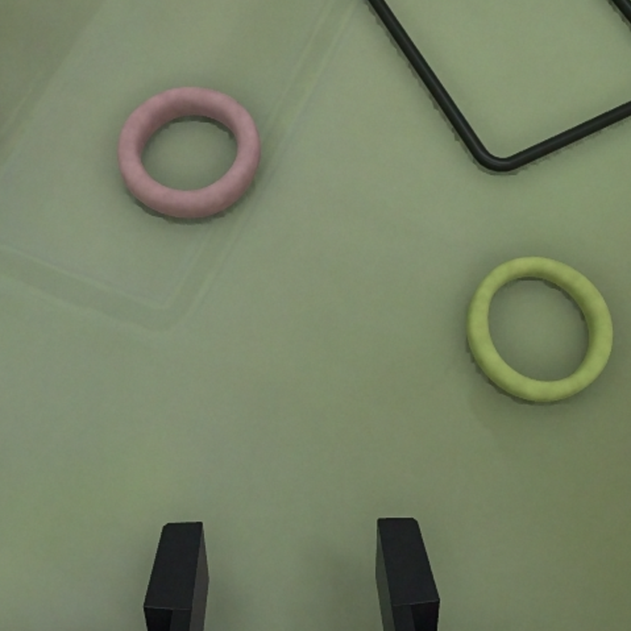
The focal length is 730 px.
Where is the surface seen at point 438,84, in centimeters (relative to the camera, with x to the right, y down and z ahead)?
(3.7, -7.1, 22.4)

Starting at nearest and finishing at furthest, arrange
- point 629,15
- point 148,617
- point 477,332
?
point 148,617, point 477,332, point 629,15

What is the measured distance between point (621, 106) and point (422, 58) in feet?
0.202

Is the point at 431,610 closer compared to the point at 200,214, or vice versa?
the point at 431,610

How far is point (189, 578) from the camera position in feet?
0.402

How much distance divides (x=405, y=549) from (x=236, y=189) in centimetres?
11.5

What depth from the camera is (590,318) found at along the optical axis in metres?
0.199

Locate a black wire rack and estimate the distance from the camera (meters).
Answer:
(530, 152), 0.217 meters

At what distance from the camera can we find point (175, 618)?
116 mm

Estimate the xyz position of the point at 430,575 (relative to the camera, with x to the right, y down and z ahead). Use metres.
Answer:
(0.019, 0.044, 0.124)

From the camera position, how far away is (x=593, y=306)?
19.8cm

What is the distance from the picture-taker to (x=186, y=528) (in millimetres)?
133

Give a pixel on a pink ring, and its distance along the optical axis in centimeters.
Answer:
(210,104), 21.5 centimeters

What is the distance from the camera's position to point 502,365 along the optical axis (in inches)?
7.50

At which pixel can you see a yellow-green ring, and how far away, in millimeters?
[600, 358], 192 millimeters

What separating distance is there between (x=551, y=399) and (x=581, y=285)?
0.109 ft

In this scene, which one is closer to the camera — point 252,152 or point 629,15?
point 252,152

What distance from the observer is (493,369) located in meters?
0.191

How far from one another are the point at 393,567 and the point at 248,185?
4.80 inches

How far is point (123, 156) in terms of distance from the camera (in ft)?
0.672
